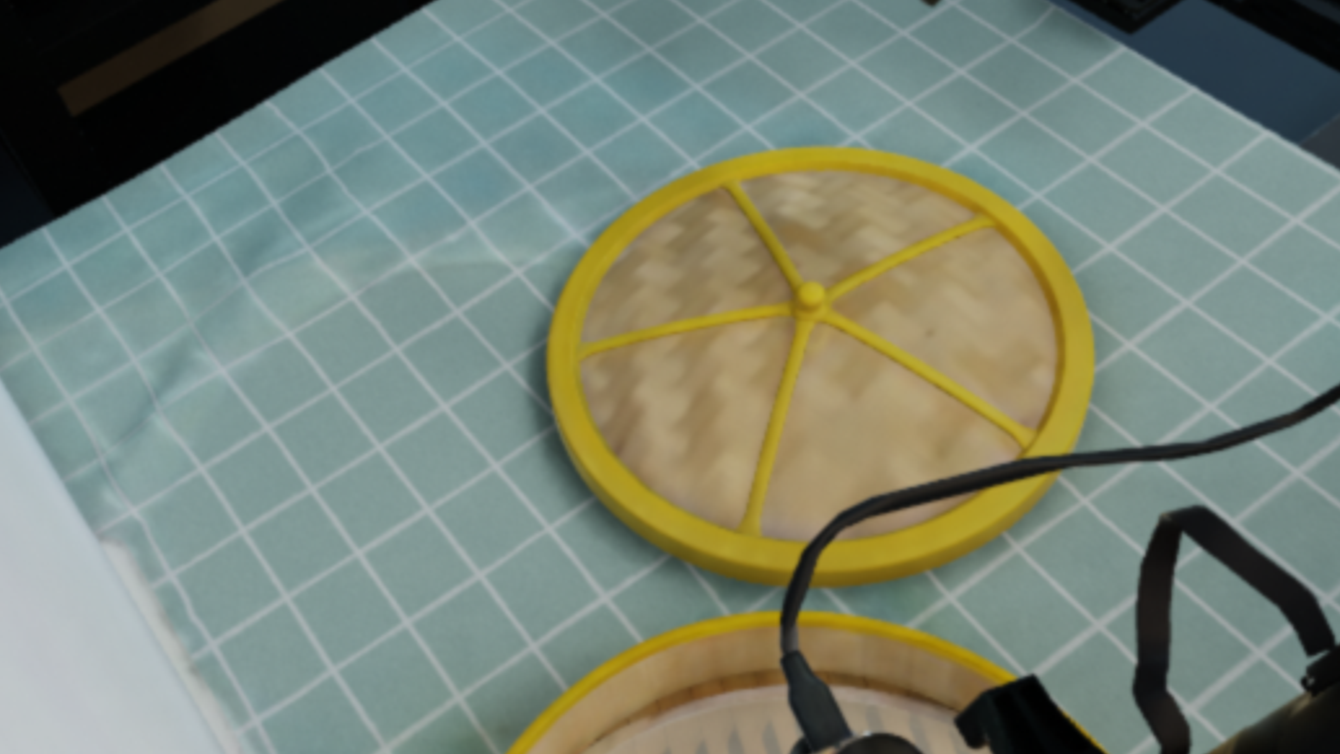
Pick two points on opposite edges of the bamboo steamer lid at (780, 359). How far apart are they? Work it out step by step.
True span ≈ 25.9 cm
Edge pixels: (570, 459), (1044, 235)
Span in pixels = √((1044 − 570)² + (459 − 235)²) = 524 px
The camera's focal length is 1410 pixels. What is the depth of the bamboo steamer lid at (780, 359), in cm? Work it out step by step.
Distance from the camera = focal length × true span ÷ span in pixels = 1410 × 25.9 ÷ 524 = 69.7 cm
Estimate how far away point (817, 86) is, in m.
0.80
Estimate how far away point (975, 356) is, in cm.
64.7
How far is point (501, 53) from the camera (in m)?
0.86
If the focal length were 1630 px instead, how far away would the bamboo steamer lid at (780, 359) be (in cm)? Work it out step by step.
Distance from the camera = focal length × true span ÷ span in pixels = 1630 × 25.9 ÷ 524 = 80.6 cm
